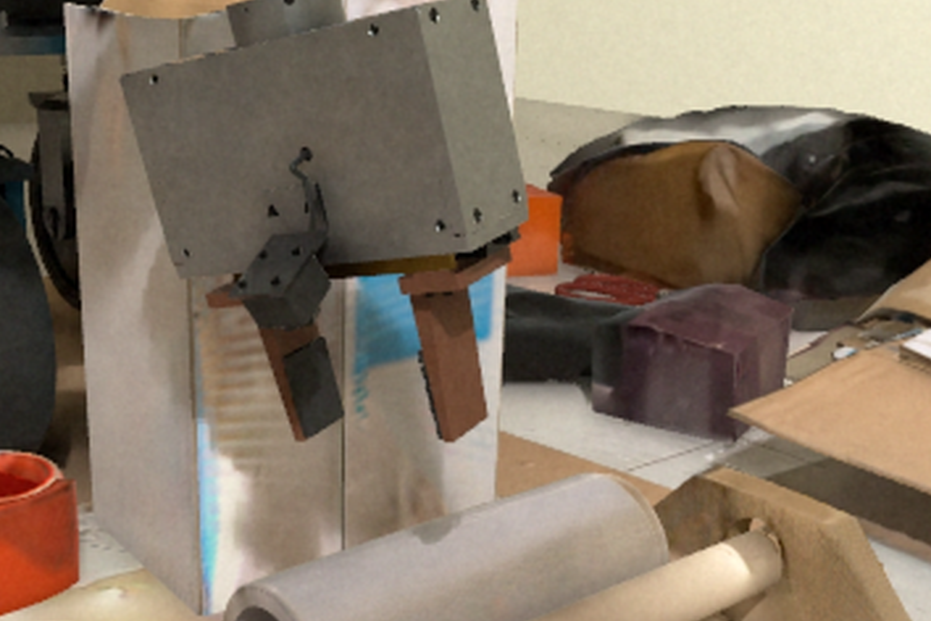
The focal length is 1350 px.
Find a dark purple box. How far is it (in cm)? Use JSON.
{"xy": [708, 353], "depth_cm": 98.6}
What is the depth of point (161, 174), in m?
0.53
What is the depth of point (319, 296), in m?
0.49
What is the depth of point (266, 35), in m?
0.48
